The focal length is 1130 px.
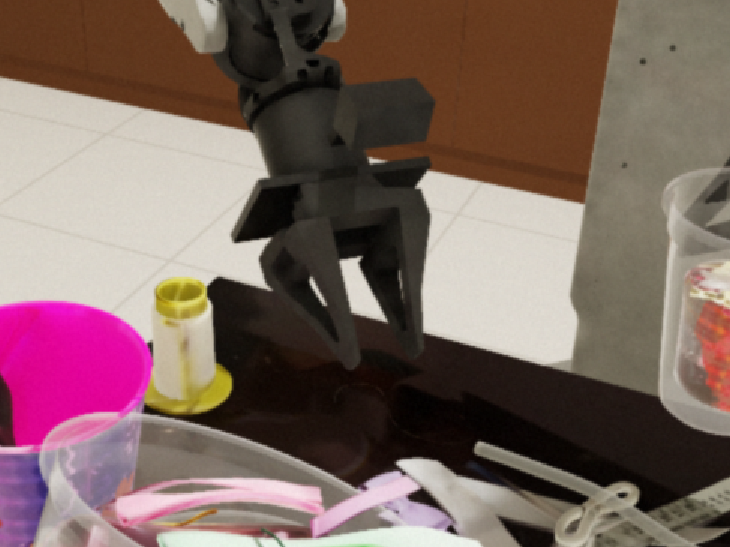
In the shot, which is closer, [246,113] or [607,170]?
[246,113]

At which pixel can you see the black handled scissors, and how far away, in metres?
(2, 393), 0.483 metres

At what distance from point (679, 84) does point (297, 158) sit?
287 millimetres

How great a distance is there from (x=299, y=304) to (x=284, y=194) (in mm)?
62

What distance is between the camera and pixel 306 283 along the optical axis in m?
0.627

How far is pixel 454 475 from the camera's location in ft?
2.039

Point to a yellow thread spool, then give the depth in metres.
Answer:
[189,310], 0.640 metres

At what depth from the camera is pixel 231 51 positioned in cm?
66.7

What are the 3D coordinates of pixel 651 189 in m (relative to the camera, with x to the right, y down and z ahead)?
(0.199, -0.059, 0.797)

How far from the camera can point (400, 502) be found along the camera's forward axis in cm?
59.4

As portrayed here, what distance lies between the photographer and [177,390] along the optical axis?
2.173 ft

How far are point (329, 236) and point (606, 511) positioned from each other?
0.204 meters

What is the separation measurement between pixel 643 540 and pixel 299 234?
0.770ft

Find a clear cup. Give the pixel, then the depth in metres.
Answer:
(729, 236), 0.497 metres

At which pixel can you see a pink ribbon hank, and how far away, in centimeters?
(132, 514), 39.1 centimeters

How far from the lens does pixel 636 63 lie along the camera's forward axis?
2.494 feet

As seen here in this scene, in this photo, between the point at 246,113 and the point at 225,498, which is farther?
the point at 246,113

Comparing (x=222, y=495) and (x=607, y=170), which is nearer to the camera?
(x=222, y=495)

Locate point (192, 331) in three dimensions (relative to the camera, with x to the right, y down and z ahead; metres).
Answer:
(-0.099, 0.034, 0.644)

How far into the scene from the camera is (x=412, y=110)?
552 millimetres

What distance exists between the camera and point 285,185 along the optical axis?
1.941 feet
